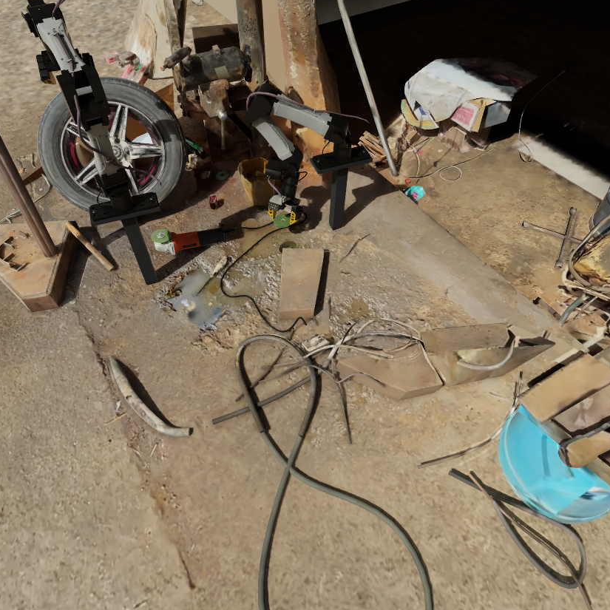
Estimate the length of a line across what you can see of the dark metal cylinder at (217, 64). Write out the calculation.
True size: about 27.9 cm
Opposite edges: (173, 78), (250, 54)
Size in the image = sqrt((250 - 173)^2 + (78 - 54)^2) = 81 px
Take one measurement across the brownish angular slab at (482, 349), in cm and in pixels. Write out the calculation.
True size: about 35.4 cm
Opposite edges: (430, 360), (543, 337)
Size in the image = sqrt((543 - 430)^2 + (360 - 337)^2) = 115 px
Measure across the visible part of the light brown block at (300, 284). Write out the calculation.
True size: about 13.5 cm
Opposite edges: (281, 283), (318, 285)
Size in the image = sqrt((318 - 281)^2 + (285 - 283)^2) = 37 px
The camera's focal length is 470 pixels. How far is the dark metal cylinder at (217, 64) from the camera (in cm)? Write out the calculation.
Depth = focal length * true size / size in the image = 470 * 27.9 / 81 = 161.9 cm
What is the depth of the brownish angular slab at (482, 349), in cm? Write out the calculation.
Depth = focal length * true size / size in the image = 470 * 35.4 / 115 = 144.7 cm
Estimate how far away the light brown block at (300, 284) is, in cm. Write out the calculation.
Depth = focal length * true size / size in the image = 470 * 13.5 / 37 = 171.5 cm
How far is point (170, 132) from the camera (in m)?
1.794
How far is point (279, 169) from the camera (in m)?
1.721
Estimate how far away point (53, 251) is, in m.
1.703
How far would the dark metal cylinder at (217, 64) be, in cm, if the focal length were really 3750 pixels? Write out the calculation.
Depth = focal length * true size / size in the image = 3750 * 27.9 / 81 = 1291.7 cm
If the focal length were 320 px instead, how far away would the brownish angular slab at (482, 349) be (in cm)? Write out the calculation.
Depth = focal length * true size / size in the image = 320 * 35.4 / 115 = 98.5 cm
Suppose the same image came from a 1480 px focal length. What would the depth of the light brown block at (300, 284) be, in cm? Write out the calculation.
Depth = focal length * true size / size in the image = 1480 * 13.5 / 37 = 540.0 cm
